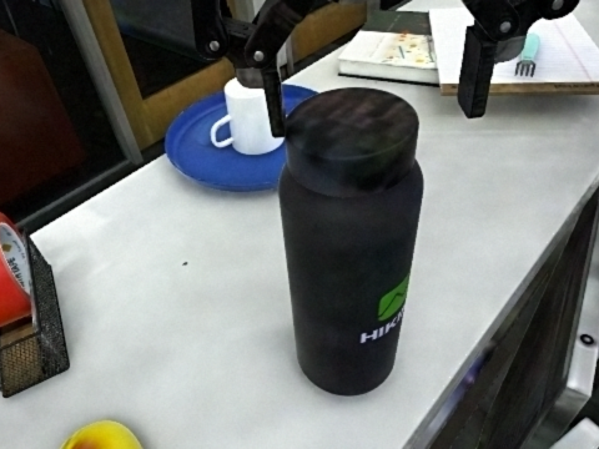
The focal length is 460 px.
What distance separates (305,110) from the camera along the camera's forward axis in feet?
0.807

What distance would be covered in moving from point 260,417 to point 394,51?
0.597m

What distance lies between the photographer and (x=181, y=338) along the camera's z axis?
0.415m

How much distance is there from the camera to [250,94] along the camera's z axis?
1.843 ft

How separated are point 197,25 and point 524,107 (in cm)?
57.9

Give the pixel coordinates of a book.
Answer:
(381, 41)

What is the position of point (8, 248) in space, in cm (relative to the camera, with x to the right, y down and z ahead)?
(-29.1, 2.4, 44.0)

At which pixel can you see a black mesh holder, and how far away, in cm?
(43, 272), 44.7 cm

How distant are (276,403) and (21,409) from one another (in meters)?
0.217

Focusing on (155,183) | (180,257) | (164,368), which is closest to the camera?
(164,368)

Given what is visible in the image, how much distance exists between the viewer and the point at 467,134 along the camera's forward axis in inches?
24.08

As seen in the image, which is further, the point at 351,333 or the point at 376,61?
the point at 376,61

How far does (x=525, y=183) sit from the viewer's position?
53.2cm

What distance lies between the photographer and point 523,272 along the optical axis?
17.41 inches

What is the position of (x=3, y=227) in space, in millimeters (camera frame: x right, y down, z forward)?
(-282, 3, 420)

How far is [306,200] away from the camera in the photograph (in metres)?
0.241

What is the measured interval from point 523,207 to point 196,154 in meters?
0.403

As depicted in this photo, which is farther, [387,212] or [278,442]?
[278,442]

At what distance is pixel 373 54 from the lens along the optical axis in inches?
29.07

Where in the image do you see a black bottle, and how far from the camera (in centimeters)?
[342, 306], 28.0 centimeters
